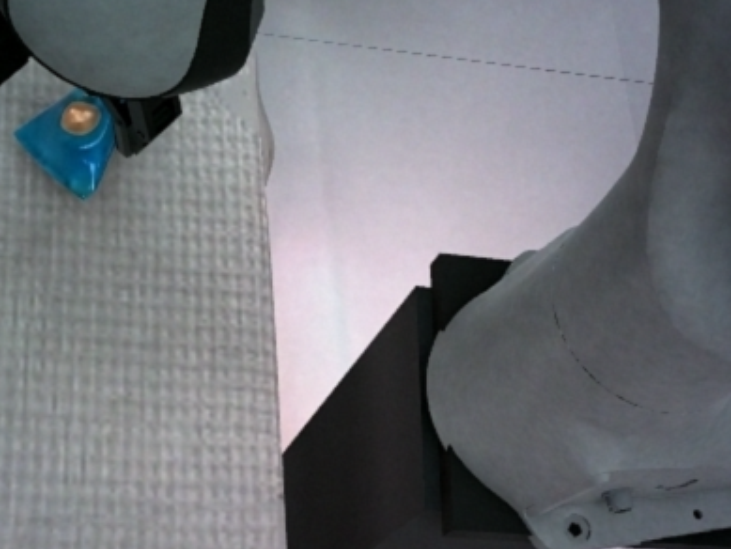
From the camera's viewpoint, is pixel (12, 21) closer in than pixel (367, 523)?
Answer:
Yes
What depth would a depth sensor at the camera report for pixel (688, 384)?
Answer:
0.567 m
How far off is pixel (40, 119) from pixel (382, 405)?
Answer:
0.283 m
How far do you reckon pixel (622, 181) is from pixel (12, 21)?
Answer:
0.275 m
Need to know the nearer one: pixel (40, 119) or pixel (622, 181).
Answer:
Pixel (622, 181)
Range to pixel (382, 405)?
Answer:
0.810 m
